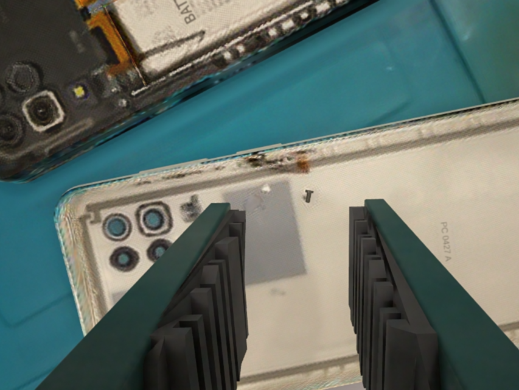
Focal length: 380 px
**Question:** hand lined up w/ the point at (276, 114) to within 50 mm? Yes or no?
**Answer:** yes

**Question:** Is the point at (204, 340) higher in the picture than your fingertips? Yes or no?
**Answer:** no

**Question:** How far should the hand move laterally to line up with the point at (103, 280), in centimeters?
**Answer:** 6.4 cm to the left

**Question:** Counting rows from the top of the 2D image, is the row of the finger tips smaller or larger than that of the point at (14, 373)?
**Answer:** smaller

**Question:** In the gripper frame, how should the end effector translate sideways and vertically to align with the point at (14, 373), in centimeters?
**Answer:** 9.6 cm to the left, 5.8 cm down

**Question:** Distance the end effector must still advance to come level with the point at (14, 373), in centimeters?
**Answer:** 3.3 cm

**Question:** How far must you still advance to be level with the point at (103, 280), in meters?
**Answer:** 0.037 m

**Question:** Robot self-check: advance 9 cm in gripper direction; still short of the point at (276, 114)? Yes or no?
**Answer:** no

